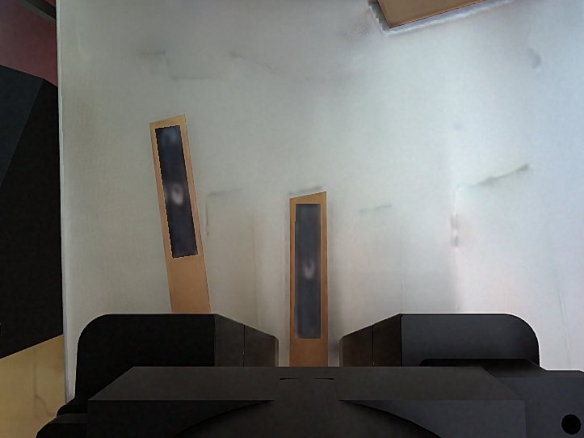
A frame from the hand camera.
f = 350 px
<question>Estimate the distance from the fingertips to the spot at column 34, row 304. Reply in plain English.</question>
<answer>My estimate: 16.2 centimeters.</answer>
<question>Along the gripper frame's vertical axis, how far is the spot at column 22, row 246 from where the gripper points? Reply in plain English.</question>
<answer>4.0 centimeters up in the wrist view.</answer>
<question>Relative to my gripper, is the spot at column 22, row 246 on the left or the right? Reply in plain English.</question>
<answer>Confirmed: left.</answer>
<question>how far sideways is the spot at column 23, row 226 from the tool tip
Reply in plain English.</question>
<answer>For the spot at column 23, row 226: 13.9 centimeters left.</answer>
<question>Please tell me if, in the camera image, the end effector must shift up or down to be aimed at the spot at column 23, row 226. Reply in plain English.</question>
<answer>Move the hand up.</answer>
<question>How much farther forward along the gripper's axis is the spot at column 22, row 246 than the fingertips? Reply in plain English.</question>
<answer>It's 3.0 centimeters.</answer>
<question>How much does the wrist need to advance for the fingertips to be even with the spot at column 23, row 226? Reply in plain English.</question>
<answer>2.6 centimeters.</answer>
